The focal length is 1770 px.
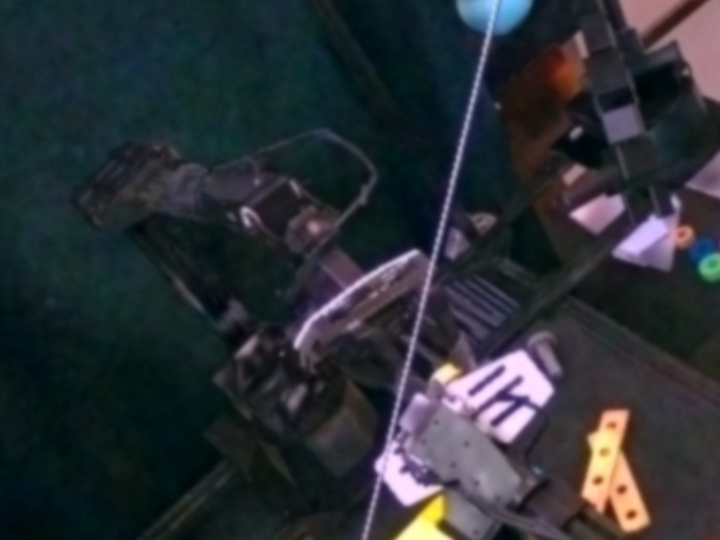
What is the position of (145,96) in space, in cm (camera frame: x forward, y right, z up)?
(197.3, -23.9, 19.2)

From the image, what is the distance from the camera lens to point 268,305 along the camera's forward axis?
2.201 m

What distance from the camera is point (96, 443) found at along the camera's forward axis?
2087 mm

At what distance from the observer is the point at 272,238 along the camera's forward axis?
5.015 feet

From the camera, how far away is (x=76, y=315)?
2048 millimetres

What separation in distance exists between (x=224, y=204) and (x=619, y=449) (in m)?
0.554

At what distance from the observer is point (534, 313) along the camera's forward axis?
82.45 inches

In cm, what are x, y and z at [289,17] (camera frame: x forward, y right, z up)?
(201.2, -8.0, 28.3)

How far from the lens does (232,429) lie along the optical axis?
2.165m

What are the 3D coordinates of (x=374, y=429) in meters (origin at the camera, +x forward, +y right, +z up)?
(2.029, 0.016, -0.183)

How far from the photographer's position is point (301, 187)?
155.7cm

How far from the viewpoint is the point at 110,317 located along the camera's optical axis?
2077 millimetres

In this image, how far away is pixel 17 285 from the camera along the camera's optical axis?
1.983 meters
